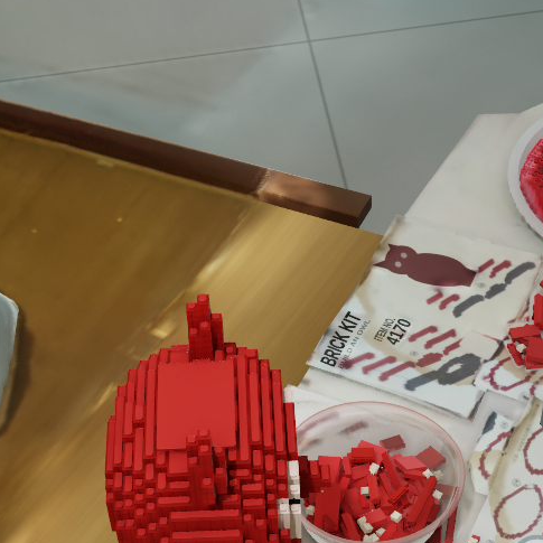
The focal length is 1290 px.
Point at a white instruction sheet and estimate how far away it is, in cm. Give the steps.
Pixel: (395, 311)
Edge pixels: (360, 280), (500, 344)
Span in the image = sqrt((500 - 360)^2 + (344 - 280)^2) = 154 px
True span: about 19.1 cm
Depth = focal length * true span / span in the image = 1290 * 19.1 / 154 = 160.0 cm
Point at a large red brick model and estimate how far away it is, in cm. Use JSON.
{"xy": [206, 446], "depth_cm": 81.0}
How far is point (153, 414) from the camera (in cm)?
88.7
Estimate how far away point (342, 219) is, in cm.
219.8
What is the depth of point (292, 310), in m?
2.051
